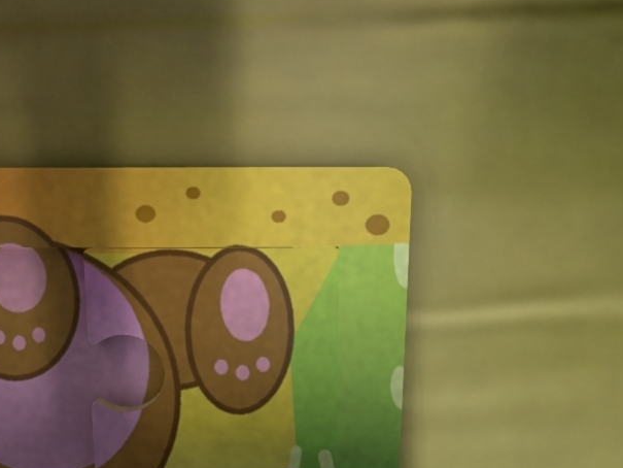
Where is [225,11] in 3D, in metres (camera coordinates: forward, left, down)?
(0.076, 0.014, -0.036)

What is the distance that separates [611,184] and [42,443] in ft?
0.351

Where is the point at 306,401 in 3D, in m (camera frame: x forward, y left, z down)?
(0.076, 0.001, 0.028)

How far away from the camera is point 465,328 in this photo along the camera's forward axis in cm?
8.5

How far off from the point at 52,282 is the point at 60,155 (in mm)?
21

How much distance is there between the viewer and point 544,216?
8.6 centimetres

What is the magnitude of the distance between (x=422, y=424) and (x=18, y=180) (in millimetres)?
81

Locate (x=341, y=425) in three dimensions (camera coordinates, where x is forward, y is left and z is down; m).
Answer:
(0.078, -0.005, 0.032)

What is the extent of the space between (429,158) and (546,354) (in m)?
0.041

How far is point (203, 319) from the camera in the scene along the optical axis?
7.3 centimetres

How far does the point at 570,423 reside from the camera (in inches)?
3.52

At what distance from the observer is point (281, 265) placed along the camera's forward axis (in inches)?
2.93

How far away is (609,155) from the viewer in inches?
3.41

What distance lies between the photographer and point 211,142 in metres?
0.077

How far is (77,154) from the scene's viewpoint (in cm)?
7.4

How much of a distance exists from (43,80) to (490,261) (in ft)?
0.266

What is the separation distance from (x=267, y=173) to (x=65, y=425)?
0.055 m

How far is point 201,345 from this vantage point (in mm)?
73
